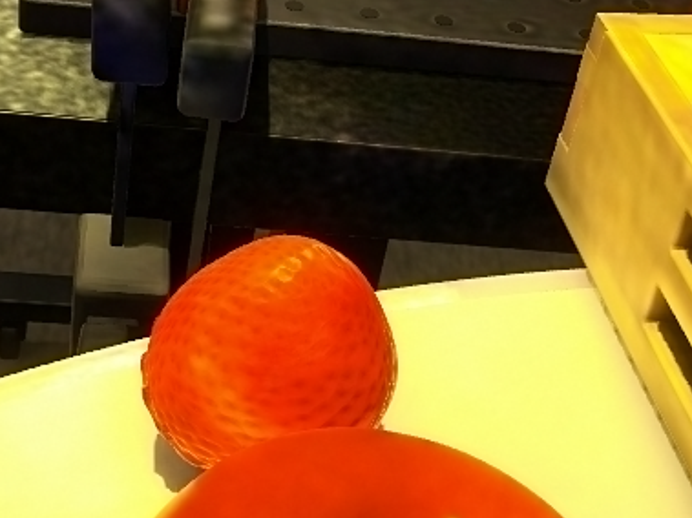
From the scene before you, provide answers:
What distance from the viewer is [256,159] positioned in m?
0.42

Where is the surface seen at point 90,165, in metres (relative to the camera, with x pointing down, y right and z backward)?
(-0.029, -0.079, -0.414)

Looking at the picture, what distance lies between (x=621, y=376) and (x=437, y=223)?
154mm

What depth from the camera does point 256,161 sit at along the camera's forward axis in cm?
41.7

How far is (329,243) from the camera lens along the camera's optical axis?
758 millimetres

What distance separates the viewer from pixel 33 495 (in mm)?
244

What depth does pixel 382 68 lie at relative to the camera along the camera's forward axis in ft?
1.48

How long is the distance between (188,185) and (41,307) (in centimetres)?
130.4

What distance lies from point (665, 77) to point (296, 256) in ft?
0.35

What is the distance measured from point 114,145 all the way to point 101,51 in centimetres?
4.9

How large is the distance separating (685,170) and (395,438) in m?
0.12

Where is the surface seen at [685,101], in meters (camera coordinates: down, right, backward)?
(-0.033, 0.072, -0.284)

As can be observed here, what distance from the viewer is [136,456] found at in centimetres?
25.5

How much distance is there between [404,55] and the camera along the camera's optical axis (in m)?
0.45

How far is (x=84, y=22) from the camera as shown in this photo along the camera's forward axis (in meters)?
0.43

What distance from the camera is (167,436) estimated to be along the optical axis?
0.24 metres

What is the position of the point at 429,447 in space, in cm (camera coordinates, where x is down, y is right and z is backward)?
(2.5, 1.1, -18.1)

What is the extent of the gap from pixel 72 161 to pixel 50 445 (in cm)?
17.4
